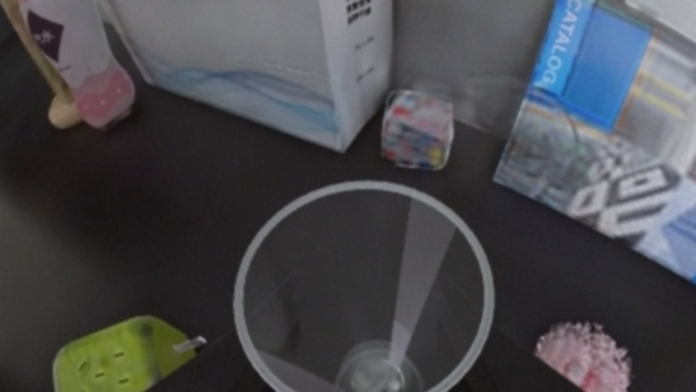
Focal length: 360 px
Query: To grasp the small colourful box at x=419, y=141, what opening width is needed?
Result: approximately 0.046 metres
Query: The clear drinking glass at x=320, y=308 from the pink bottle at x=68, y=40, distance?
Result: approximately 0.309 metres
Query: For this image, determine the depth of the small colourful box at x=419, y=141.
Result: approximately 0.234 metres
